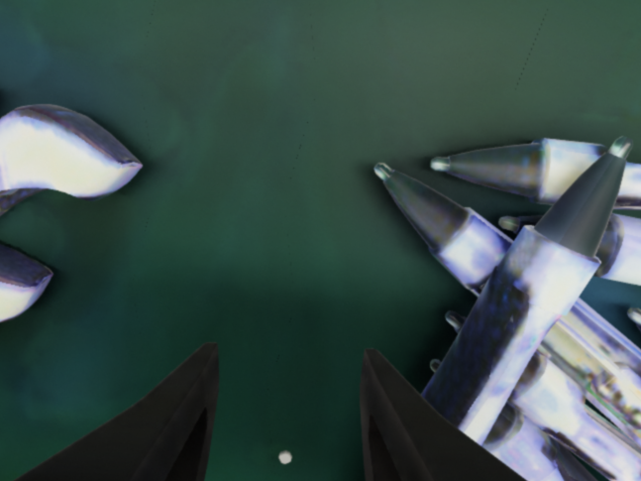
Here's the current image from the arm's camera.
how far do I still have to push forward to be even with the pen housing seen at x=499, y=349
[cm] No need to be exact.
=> 2 cm.
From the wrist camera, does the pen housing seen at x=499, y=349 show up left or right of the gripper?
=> Right.
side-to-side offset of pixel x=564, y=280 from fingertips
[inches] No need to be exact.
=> Right: 3 in.
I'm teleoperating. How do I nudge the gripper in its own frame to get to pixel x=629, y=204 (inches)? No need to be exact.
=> Right: 4 in; up: 1 in; forward: 2 in.
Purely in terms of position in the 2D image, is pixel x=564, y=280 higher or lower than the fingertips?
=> Higher.
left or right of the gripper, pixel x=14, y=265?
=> Left.
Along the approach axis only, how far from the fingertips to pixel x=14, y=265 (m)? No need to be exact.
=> 0.06 m.
